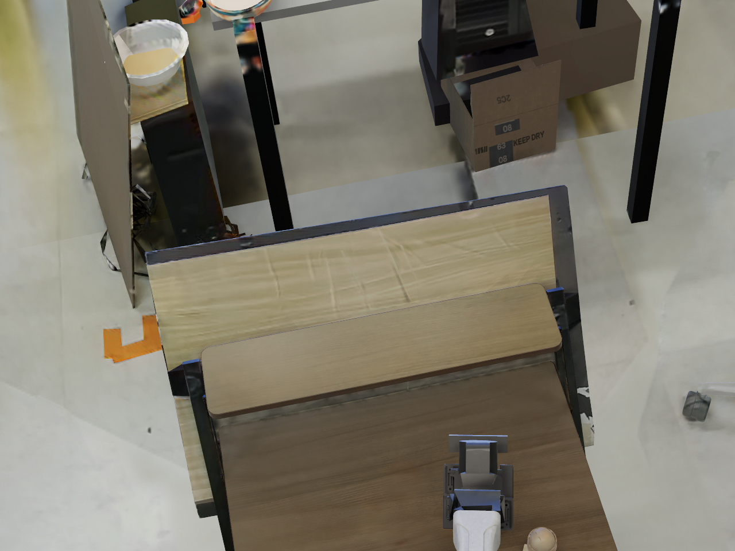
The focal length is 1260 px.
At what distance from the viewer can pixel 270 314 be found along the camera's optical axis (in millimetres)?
2274

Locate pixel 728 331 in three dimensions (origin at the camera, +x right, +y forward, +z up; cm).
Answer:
(91.5, 320.1, -14.2)

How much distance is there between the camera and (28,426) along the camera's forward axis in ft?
10.408

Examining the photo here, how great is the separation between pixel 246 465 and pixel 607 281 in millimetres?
1402

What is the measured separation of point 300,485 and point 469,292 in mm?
462

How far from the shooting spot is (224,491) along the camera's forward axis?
7.602ft

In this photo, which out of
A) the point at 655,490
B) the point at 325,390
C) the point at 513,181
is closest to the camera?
the point at 325,390

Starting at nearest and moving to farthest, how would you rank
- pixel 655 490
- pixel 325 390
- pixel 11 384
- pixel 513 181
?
1. pixel 325 390
2. pixel 655 490
3. pixel 11 384
4. pixel 513 181

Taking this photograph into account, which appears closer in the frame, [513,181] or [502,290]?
[502,290]

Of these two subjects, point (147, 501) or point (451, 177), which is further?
point (451, 177)

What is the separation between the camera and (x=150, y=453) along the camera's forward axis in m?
3.098

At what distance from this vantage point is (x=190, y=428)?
2.308 metres

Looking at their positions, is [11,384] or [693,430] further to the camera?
[11,384]

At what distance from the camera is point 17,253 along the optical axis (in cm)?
352.9

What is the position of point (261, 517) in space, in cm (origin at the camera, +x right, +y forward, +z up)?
(-18.4, 219.1, -42.1)

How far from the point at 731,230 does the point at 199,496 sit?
5.762 feet

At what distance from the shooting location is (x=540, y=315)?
2.249 metres

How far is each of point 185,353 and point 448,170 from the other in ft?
4.966

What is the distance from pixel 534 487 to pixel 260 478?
0.481m

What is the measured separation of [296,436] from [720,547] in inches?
44.32

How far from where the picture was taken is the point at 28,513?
3.019m

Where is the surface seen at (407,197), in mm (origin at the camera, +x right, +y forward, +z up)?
(114, 3556, 219)

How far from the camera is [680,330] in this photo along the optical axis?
3.213 meters
